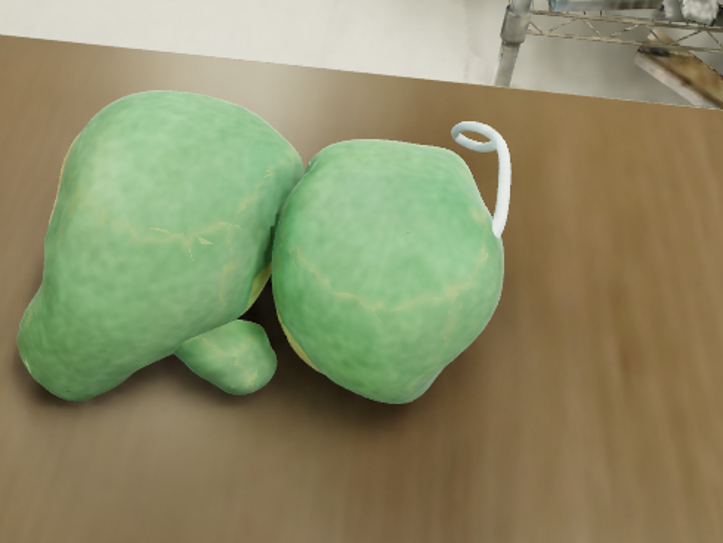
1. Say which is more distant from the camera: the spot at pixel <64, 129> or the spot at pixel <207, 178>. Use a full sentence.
Ranking the spot at pixel <64, 129> and the spot at pixel <207, 178> by depth, the farther comes out as the spot at pixel <64, 129>.
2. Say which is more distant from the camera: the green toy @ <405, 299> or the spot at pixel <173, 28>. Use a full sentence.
Ranking the green toy @ <405, 299> and the spot at pixel <173, 28> by depth, the farther comes out as the spot at pixel <173, 28>.
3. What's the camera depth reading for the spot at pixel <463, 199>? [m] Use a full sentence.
The estimated depth of the spot at pixel <463, 199> from the camera is 0.129 metres.
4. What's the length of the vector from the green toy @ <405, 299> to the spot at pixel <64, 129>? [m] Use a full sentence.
In the real scene, the green toy @ <405, 299> and the spot at pixel <64, 129> are separated by 0.088 metres, point to point.
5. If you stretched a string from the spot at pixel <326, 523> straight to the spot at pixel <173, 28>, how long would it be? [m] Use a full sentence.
The distance of the spot at pixel <326, 523> from the spot at pixel <173, 28> is about 1.382 metres.
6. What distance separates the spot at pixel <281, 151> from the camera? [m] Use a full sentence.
Measured from the camera, the spot at pixel <281, 151> is 0.132 metres away.
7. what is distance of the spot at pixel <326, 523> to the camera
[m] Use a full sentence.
The scene depth at the spot at pixel <326, 523> is 0.127 metres.
